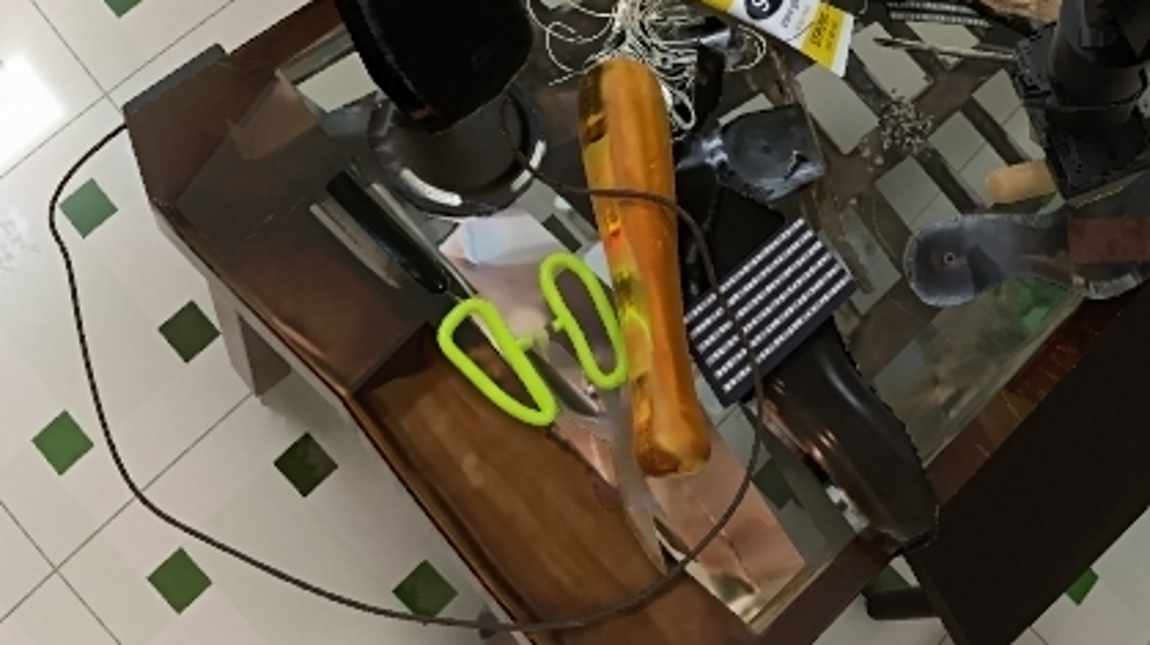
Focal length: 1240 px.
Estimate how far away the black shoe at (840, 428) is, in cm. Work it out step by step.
Actual size ~ 22.8 cm
Opposite edges: (746, 195), (893, 557)
Size in pixels = sqrt((893 - 746)**2 + (557 - 195)**2) = 391 px
Depth = focal length * actual size / size in pixels = 1240 * 22.8 / 391 = 72.3 cm
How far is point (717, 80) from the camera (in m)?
0.754
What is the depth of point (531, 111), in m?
0.713
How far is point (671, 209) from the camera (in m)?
0.686
